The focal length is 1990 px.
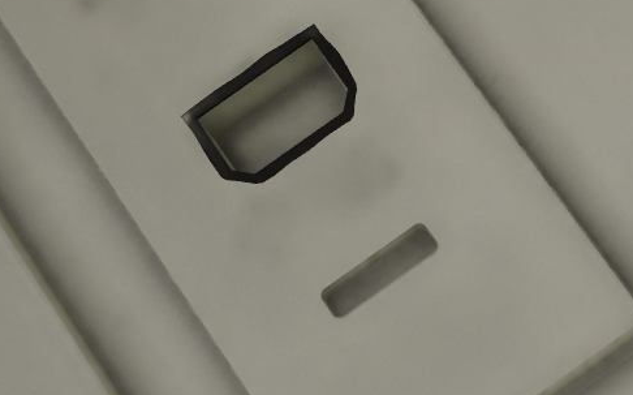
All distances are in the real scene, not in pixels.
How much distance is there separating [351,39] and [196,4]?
23mm

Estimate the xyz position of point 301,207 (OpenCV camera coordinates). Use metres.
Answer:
(-0.002, 0.001, 0.274)

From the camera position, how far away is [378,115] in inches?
10.83

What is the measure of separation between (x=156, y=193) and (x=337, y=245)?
2.7cm

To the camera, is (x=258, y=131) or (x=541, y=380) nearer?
(x=541, y=380)

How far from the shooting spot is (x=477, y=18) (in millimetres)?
285

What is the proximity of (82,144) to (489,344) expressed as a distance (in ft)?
0.213

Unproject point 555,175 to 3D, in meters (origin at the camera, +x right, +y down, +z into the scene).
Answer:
(0.033, -0.003, 0.277)

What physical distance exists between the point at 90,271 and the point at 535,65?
0.070m

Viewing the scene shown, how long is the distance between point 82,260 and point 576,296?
7.2cm

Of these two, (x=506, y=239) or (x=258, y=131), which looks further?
(x=258, y=131)

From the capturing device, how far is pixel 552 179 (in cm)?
27.7

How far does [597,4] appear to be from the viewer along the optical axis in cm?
28.2

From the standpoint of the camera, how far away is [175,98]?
0.923ft

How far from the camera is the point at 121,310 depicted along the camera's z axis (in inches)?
11.18

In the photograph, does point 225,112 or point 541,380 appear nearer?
point 541,380

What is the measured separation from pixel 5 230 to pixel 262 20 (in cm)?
4.6

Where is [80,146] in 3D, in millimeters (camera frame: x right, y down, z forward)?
(-34, -7, 291)

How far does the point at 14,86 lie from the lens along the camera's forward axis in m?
0.296

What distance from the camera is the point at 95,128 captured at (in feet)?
0.927

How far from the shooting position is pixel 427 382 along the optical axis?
0.868 feet
